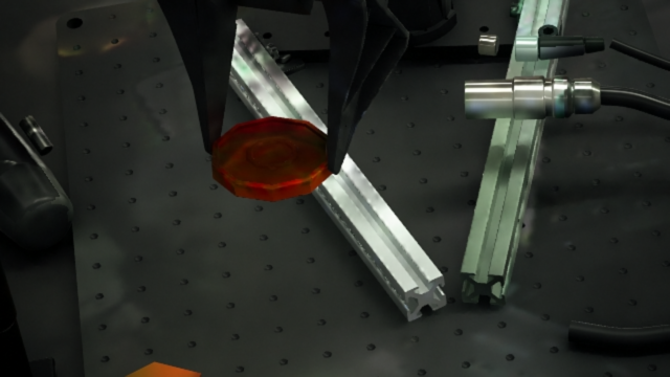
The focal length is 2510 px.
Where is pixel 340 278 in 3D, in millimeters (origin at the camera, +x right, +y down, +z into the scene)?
(3, 53, 1482)

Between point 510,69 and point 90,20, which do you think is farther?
point 90,20

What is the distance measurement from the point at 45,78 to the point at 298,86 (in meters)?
0.17

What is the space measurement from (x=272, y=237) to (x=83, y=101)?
0.18 m

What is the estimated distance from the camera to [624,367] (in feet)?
4.63

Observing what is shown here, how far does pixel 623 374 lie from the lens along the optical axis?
1.41 meters

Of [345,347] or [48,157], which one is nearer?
[345,347]

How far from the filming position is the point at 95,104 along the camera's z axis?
5.295 feet

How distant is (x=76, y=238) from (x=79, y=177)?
0.05 metres

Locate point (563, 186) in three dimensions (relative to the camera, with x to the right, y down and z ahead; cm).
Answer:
(13.8, -0.1, 151.7)

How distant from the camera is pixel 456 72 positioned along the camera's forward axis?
160.0 centimetres

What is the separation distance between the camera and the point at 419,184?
153.1 centimetres

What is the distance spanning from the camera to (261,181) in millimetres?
1252

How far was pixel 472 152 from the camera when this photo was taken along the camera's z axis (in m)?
1.55

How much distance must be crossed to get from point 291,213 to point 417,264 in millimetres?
110

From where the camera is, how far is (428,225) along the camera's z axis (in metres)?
1.50
